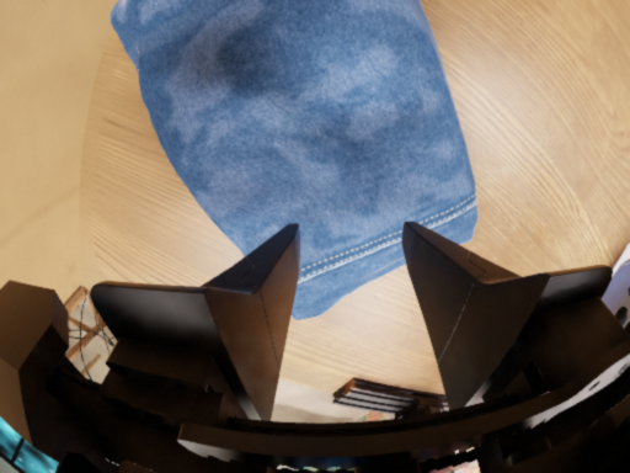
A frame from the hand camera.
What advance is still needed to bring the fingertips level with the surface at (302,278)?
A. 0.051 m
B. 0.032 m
A
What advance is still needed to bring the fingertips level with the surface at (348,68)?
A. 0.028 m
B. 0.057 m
B
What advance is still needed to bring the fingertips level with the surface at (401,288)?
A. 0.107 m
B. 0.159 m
A
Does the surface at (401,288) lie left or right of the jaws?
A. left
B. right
B
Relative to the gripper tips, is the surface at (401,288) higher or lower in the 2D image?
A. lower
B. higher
A
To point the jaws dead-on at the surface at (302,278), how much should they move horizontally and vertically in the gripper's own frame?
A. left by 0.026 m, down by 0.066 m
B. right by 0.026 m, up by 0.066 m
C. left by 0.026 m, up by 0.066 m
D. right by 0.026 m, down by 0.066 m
A
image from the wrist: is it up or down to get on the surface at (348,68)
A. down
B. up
B
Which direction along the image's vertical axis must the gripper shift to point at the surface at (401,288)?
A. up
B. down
B
